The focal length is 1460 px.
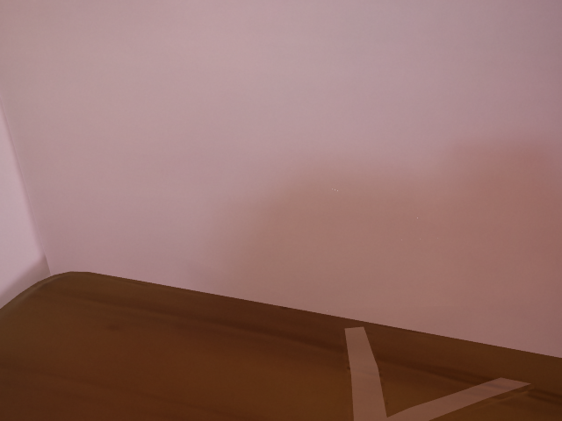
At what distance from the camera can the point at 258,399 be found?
0.507 meters

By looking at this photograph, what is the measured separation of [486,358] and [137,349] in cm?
13.1

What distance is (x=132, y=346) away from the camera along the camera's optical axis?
1.797 feet

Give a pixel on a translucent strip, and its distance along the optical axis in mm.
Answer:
[366,401], 494 mm

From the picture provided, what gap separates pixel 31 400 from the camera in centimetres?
52.8

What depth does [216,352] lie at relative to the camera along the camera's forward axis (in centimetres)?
53.6

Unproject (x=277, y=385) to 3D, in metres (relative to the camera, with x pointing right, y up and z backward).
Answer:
(-0.001, -0.061, -0.512)

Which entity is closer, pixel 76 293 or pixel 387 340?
pixel 387 340

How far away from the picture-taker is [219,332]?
546 mm

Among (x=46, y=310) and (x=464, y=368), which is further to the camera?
(x=46, y=310)

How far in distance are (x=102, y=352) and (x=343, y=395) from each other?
0.100 metres

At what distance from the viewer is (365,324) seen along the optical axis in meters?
0.536

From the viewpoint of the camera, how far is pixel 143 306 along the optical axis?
0.570 m

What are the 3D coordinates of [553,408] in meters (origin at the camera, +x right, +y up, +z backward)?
(0.089, -0.065, -0.478)

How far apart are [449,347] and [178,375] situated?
0.098 m

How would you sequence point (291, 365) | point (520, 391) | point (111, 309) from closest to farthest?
1. point (520, 391)
2. point (291, 365)
3. point (111, 309)

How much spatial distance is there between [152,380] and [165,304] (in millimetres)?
48

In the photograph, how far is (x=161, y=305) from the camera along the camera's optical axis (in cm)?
56.9
